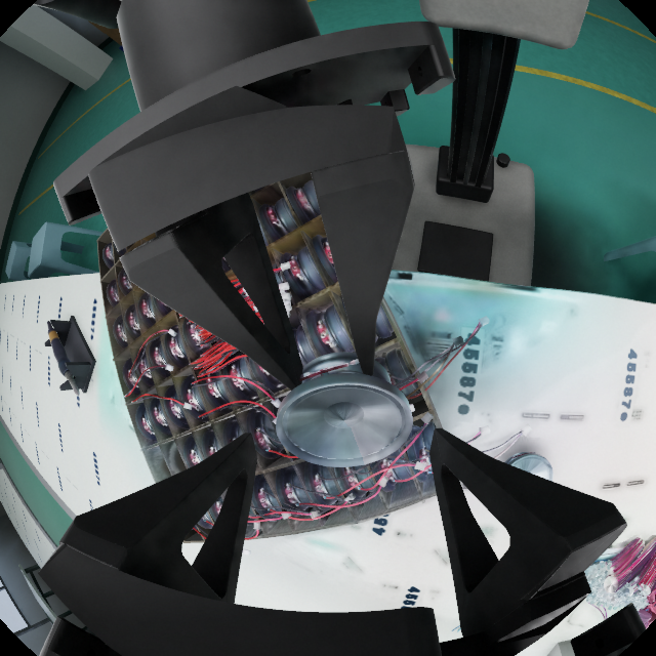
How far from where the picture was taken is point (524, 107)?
851mm

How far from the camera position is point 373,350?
0.316 feet

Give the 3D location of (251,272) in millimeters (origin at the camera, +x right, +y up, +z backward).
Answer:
(-29, 21, -112)

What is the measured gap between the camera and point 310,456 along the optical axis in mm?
126

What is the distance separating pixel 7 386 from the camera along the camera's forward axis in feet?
2.215

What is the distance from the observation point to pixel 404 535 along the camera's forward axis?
0.850 feet

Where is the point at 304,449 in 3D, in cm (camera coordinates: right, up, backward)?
(-1.0, -5.3, -12.4)

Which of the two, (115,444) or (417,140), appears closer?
(115,444)

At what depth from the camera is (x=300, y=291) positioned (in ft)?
0.831

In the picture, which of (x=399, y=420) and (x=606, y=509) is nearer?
(x=606, y=509)

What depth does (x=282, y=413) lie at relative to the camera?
0.109 metres

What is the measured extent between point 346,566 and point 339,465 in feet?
0.850

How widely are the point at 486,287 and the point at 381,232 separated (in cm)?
23.5

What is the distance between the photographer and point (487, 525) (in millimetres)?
234

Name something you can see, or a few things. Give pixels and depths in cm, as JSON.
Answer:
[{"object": "brown grid tray", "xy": [165, 454], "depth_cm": 28.8}]

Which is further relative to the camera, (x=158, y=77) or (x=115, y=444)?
(x=115, y=444)

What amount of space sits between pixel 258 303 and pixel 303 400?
40mm

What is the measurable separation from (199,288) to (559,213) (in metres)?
1.223
